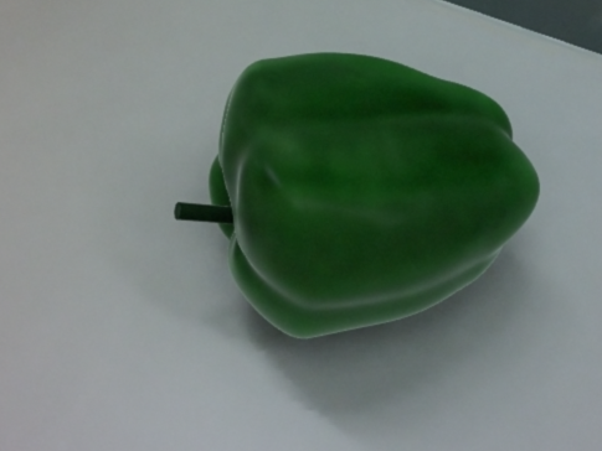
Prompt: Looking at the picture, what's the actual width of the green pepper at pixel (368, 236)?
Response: around 80 mm

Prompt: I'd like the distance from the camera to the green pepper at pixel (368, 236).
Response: around 143 mm

